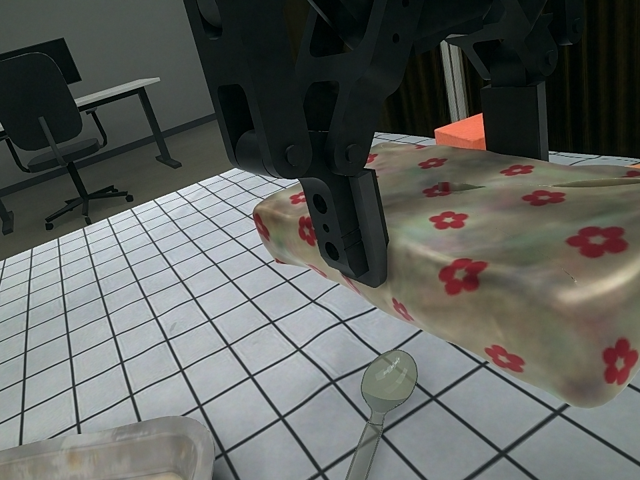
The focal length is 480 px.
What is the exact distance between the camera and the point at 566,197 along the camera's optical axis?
145 mm

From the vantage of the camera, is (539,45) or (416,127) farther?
(416,127)

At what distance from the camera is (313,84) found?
0.452 feet

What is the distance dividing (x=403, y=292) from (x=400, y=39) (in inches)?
2.71

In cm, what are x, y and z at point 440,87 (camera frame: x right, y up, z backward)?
(25.7, 32.8, -104.8)

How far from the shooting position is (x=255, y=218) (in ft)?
0.66

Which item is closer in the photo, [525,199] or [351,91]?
[351,91]

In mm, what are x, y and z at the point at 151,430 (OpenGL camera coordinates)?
(-97, -109, -270)

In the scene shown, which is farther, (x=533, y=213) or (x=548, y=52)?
(x=548, y=52)

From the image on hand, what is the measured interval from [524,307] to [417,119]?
3.361 feet

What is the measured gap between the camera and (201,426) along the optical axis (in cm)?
26.2

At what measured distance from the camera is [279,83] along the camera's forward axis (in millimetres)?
111

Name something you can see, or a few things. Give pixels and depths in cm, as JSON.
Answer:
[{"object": "translucent spoon", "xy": [399, 380], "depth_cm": 28.7}]

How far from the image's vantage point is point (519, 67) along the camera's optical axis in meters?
0.18

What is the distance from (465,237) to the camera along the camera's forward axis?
0.453 ft

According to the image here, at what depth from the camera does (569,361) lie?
10.5 cm

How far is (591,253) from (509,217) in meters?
0.03

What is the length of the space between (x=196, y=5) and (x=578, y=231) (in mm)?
107
